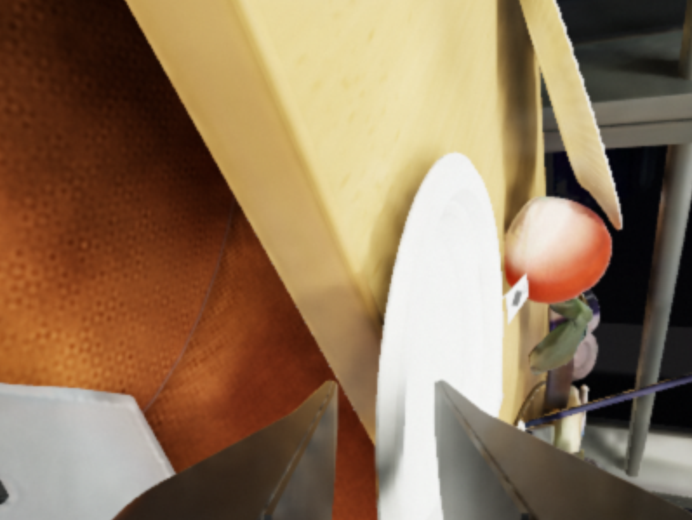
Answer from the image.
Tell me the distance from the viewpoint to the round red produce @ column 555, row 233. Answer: 33.9 centimeters
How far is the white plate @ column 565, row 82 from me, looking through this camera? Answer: 31.1 centimeters
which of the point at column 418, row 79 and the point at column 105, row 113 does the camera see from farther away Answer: The point at column 105, row 113
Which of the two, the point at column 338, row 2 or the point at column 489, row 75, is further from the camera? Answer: The point at column 489, row 75
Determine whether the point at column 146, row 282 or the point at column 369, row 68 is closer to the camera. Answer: The point at column 369, row 68
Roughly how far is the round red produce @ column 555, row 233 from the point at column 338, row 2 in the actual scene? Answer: 24.9 centimeters
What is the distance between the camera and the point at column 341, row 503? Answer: 43.8 centimeters
